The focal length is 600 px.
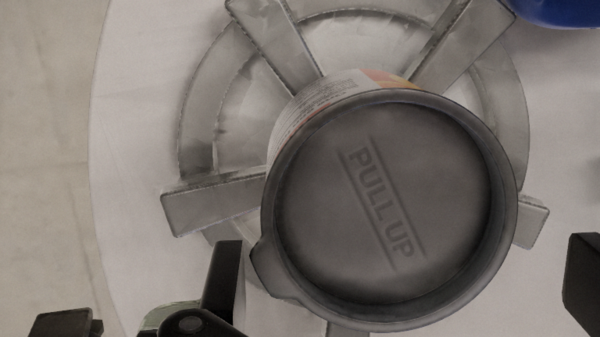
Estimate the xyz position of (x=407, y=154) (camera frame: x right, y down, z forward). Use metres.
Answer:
(0.028, -0.004, 0.157)

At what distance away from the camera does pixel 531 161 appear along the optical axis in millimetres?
235

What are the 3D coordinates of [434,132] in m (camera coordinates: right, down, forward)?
(0.035, -0.009, 0.155)

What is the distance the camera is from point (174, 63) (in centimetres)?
22.0

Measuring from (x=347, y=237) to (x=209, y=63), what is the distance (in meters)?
0.086

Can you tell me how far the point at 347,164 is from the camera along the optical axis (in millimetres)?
157

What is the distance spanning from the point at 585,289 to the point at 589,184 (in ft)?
0.337

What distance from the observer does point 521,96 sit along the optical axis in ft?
0.709

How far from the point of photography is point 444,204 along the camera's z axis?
16.1cm

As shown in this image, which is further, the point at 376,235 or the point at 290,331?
the point at 290,331

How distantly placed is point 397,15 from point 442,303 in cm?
10.6

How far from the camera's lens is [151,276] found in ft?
0.794

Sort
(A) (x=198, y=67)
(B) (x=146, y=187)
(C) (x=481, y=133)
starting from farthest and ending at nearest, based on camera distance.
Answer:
1. (B) (x=146, y=187)
2. (A) (x=198, y=67)
3. (C) (x=481, y=133)

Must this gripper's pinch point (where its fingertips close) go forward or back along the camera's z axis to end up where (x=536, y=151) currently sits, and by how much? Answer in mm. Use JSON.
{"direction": "forward", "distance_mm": 64}

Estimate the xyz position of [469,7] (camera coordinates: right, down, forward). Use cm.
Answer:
(5.5, -5.2, 19.3)

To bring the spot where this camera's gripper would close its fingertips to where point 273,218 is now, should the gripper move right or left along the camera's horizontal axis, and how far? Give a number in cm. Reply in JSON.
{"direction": "left", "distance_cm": 3.4}

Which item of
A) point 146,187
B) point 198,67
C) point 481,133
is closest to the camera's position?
point 481,133

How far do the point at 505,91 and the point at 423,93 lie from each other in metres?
0.086

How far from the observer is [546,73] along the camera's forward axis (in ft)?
0.741

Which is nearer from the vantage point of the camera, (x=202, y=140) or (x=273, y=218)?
(x=273, y=218)

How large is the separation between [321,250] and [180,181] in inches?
2.87

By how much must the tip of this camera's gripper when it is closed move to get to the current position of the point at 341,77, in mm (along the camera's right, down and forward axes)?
(-14, -51, 13)

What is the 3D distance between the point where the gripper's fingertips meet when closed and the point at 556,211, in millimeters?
105

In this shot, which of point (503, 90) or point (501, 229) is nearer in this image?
point (501, 229)

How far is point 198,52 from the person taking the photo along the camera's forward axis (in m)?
0.219

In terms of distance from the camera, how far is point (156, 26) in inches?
8.51

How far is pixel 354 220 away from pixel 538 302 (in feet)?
0.432
